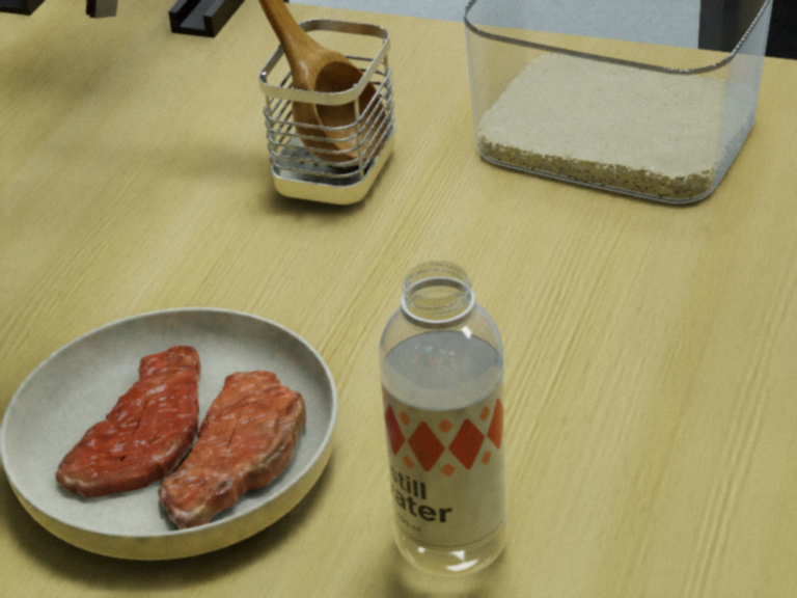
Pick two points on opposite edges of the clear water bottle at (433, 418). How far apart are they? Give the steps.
True size ~ 6.6 cm
Edge pixels: (384, 420), (505, 417)
Size in the image = sqrt((505 - 384)**2 + (420 - 417)**2) = 121 px
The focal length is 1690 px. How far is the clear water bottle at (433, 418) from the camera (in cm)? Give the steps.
Depth = focal length * true size / size in the image = 1690 * 6.6 / 121 = 92.2 cm
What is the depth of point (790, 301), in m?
1.145
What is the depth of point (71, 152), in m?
1.345
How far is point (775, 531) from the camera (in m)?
0.982
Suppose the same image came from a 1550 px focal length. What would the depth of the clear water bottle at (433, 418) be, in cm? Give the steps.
Depth = focal length * true size / size in the image = 1550 * 6.6 / 121 = 84.5 cm
